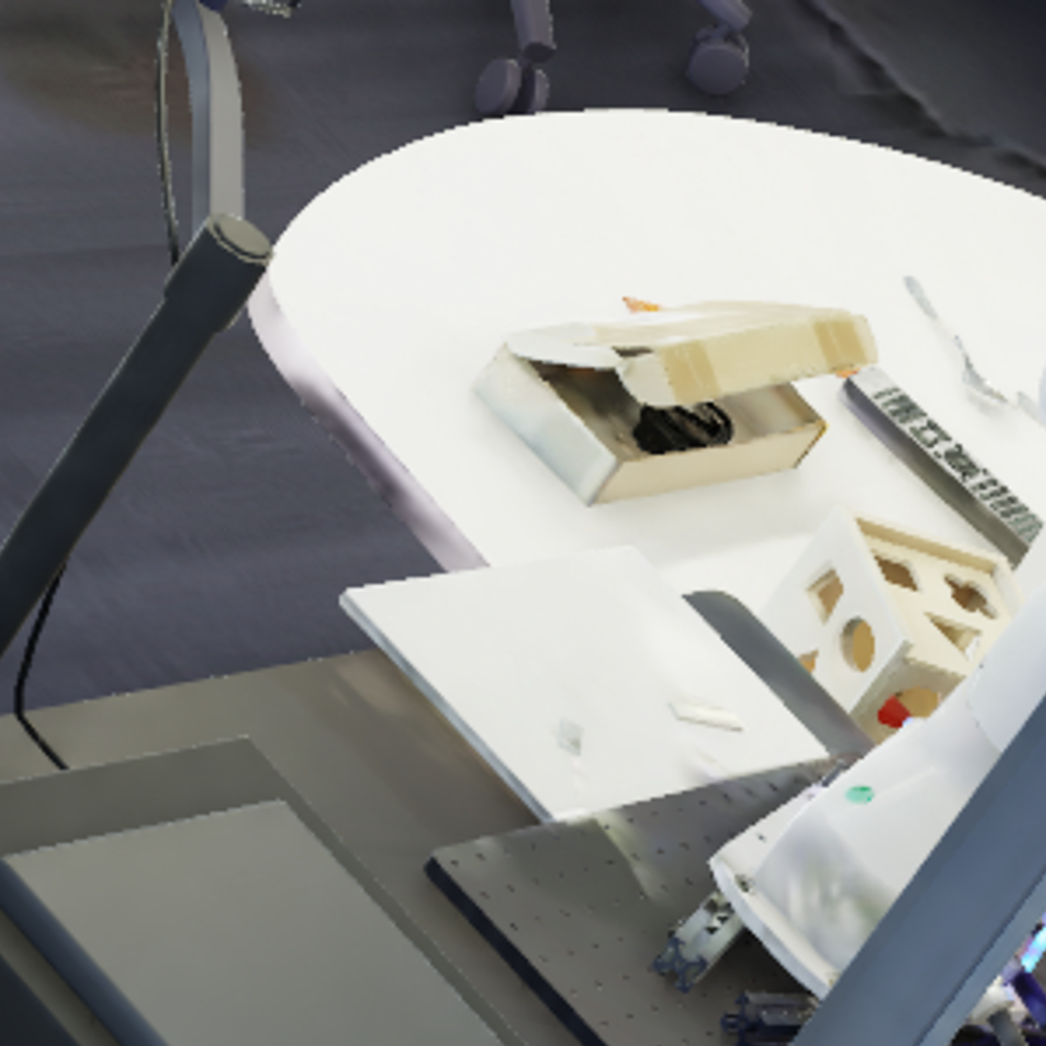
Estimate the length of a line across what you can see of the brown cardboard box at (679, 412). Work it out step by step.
Actual span ≈ 12.9 cm
Edge pixels: (665, 308), (690, 489)
Span in the image = √((690 − 665)² + (489 − 308)²) = 183 px
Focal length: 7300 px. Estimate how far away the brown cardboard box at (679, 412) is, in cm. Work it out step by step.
Distance from the camera = focal length × actual span ÷ span in the image = 7300 × 12.9 ÷ 183 = 514.6 cm
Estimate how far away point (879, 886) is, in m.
4.078
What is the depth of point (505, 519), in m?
4.729
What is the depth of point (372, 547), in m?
6.245
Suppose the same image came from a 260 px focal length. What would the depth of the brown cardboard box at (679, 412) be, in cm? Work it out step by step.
Distance from the camera = focal length × actual span ÷ span in the image = 260 × 12.9 ÷ 183 = 18.3 cm
